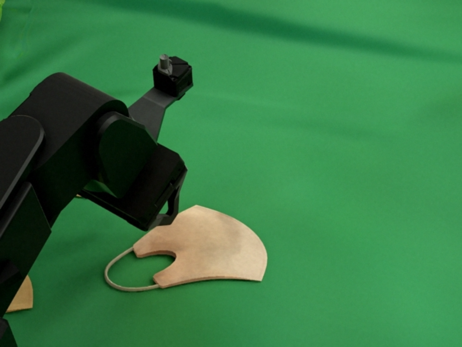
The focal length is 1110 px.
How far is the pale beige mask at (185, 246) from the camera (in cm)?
105.4
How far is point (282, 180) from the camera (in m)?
1.140
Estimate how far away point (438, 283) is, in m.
1.036
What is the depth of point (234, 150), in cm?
117.3
